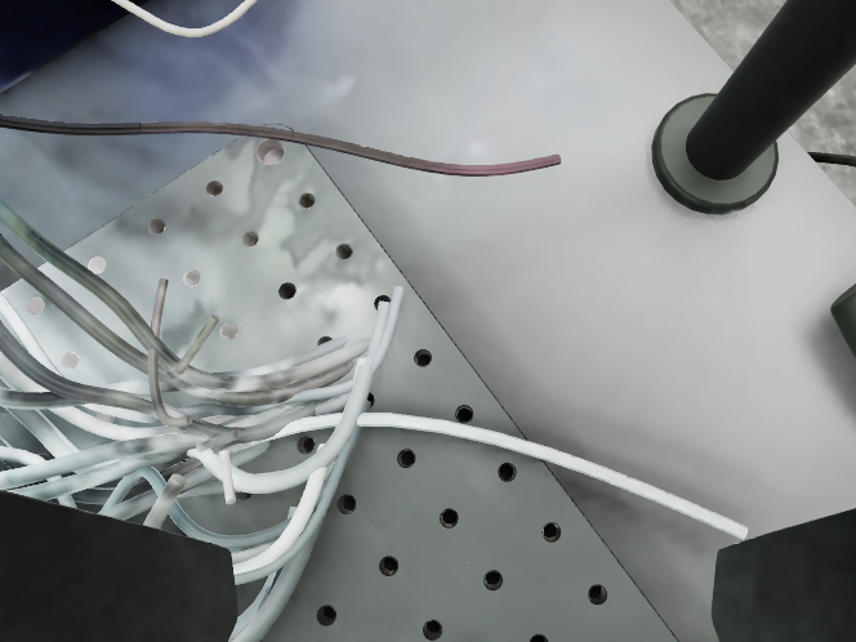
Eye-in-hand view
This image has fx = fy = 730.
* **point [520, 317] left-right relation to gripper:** Right
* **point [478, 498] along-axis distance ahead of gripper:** 5 in
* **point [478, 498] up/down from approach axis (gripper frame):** Down 3 in
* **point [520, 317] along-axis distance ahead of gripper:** 7 in
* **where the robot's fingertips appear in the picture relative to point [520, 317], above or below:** Below
